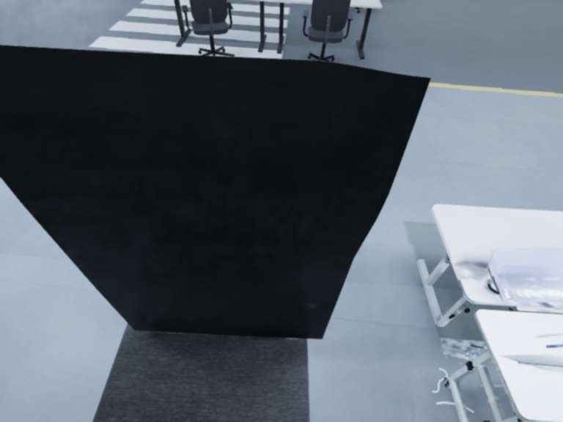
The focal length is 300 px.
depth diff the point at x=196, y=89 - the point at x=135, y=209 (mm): -184
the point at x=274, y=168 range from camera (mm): 606
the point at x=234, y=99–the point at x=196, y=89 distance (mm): 66
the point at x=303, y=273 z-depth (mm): 880
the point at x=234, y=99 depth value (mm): 524
